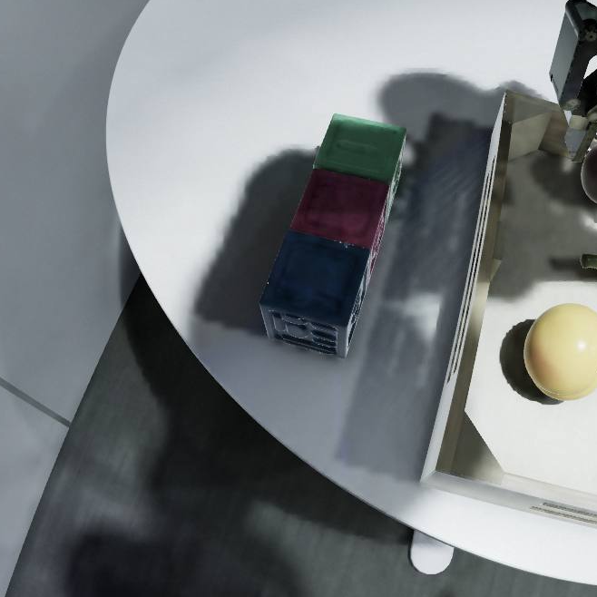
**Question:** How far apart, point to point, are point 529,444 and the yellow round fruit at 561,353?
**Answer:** 6.8 cm

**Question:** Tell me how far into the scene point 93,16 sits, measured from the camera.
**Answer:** 83.2 cm

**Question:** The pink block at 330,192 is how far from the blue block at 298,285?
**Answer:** 7.1 cm

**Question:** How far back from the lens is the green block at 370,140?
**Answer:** 38.1 cm

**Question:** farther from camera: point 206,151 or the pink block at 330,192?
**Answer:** Point 206,151

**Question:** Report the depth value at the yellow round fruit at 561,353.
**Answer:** 29.3 cm

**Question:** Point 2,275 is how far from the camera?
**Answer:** 80.7 cm

